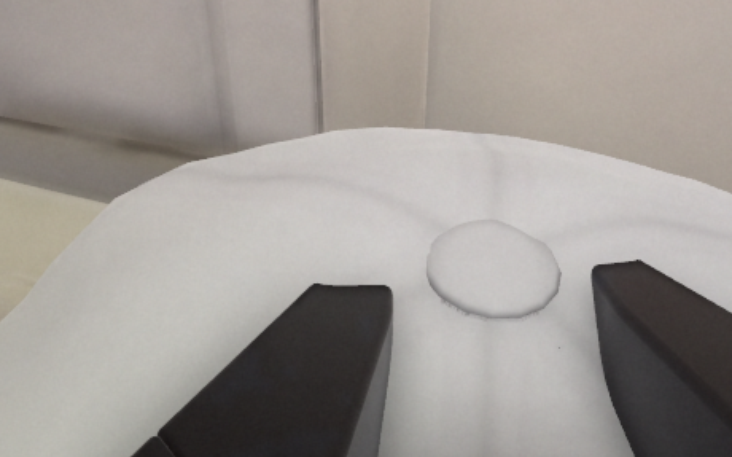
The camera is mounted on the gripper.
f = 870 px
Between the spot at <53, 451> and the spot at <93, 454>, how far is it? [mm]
4 millimeters
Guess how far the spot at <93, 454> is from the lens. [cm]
6.6 centimeters
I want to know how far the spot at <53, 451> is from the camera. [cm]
6.7 centimeters
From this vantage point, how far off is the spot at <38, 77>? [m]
0.611 meters
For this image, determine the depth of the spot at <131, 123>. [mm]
606 millimeters
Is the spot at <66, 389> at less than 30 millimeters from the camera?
no
